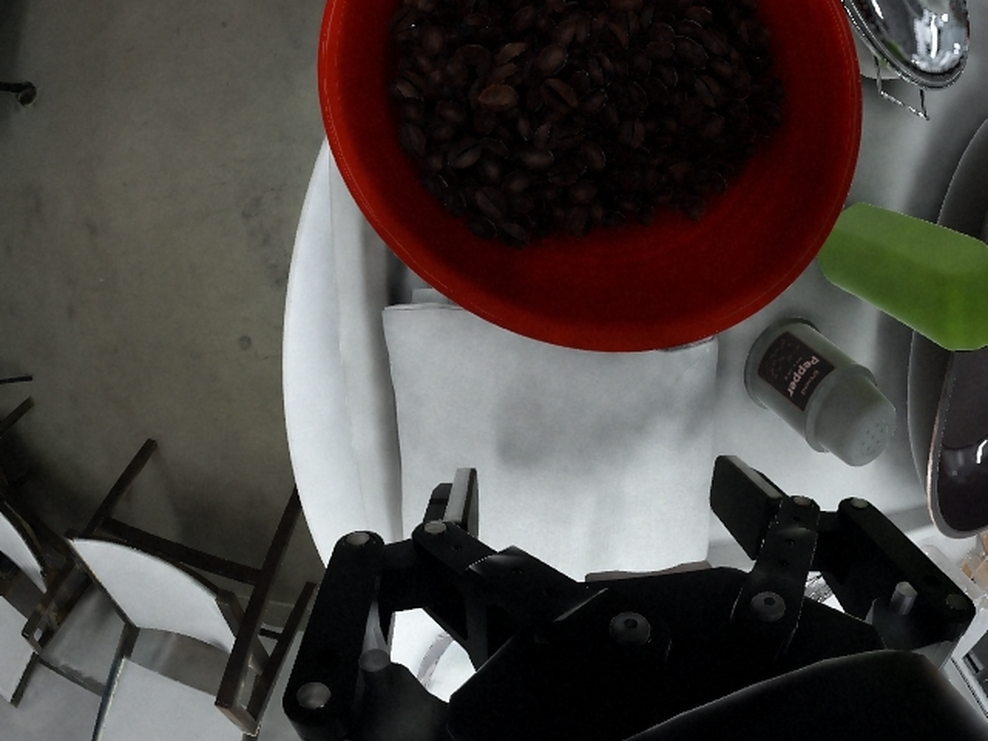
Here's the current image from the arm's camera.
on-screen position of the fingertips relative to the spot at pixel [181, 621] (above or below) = Above.
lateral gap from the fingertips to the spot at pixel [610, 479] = Right by 1.0 cm.
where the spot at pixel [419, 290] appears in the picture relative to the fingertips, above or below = Above.
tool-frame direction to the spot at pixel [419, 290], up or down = Up.
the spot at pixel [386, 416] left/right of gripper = Left.
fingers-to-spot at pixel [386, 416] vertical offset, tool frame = Up by 1.5 cm.
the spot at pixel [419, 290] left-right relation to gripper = Left.
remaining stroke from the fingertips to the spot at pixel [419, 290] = 1.6 cm.
